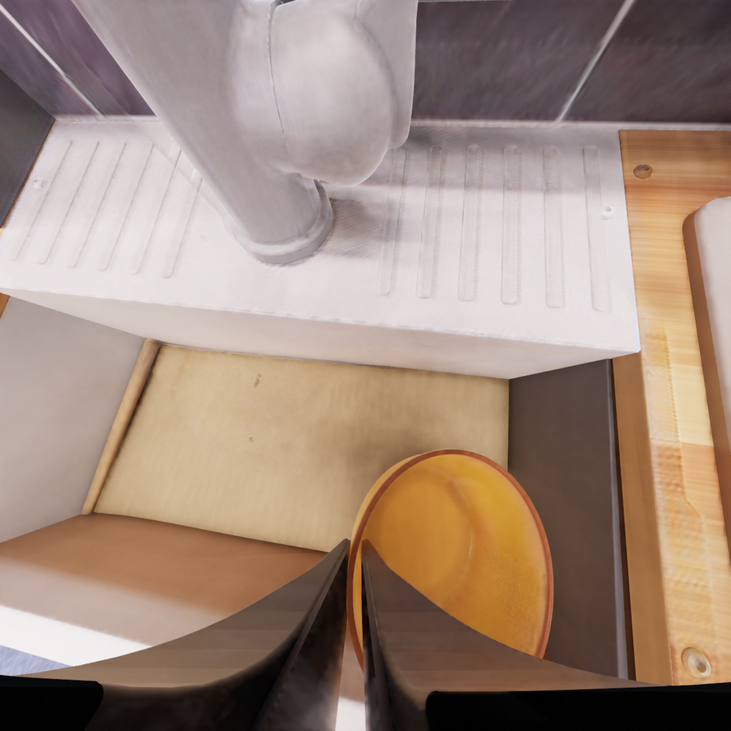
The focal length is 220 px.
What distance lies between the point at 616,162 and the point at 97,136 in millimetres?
283

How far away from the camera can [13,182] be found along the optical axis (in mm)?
124

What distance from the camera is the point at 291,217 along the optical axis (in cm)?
9.0

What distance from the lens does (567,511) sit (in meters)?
0.11

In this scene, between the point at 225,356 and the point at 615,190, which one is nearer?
the point at 615,190

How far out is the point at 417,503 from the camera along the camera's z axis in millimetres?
110

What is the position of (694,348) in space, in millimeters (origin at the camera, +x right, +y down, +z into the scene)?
(130, -7, 86)

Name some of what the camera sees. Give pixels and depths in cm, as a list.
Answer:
- sink (317, 458): 17.8 cm
- tap lever (356, 71): 5.1 cm

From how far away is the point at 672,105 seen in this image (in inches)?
3.84

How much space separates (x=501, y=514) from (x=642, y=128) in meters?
0.20

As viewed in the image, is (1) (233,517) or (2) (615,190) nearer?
(2) (615,190)

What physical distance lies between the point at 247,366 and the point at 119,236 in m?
0.11

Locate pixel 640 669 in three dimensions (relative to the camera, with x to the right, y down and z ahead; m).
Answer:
(0.097, 0.107, 0.077)

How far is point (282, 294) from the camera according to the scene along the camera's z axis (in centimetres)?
10.3

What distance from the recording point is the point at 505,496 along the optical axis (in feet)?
0.32

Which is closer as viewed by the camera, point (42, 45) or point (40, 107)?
point (42, 45)

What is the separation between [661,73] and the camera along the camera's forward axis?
0.294 ft

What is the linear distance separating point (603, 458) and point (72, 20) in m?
0.30
